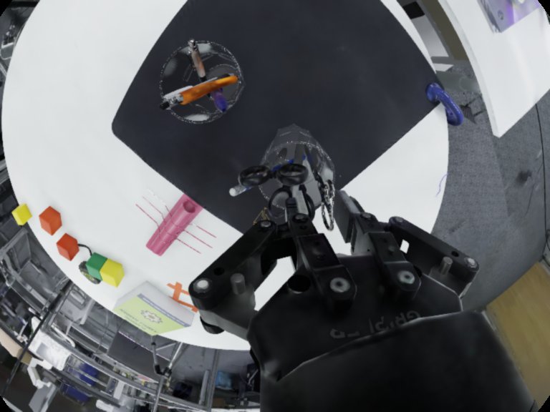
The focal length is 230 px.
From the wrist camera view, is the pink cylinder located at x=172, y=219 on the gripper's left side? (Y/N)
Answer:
Y
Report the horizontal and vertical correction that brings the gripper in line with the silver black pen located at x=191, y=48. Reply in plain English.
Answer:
Just 103 mm to the left and 123 mm up.
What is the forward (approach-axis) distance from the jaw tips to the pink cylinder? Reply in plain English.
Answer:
Estimated 182 mm.
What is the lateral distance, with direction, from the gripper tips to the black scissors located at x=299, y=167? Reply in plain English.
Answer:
About 9 mm to the left.
